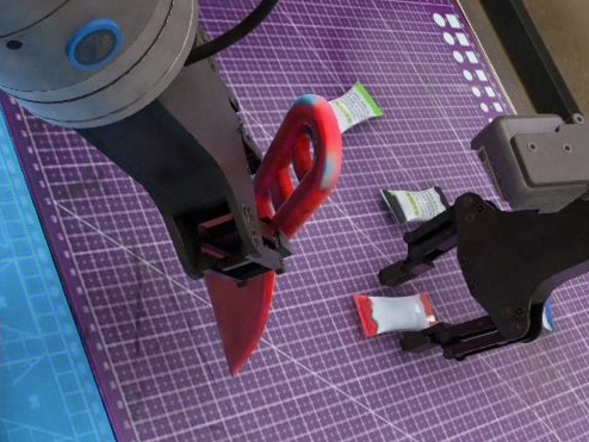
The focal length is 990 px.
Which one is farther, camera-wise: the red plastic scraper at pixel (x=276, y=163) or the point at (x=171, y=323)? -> the point at (x=171, y=323)
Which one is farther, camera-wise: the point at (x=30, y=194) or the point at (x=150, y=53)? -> the point at (x=30, y=194)
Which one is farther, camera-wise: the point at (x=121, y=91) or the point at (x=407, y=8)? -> the point at (x=407, y=8)
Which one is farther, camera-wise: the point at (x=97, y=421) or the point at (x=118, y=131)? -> the point at (x=97, y=421)
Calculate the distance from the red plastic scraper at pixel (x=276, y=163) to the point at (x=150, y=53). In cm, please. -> ~15.0 cm
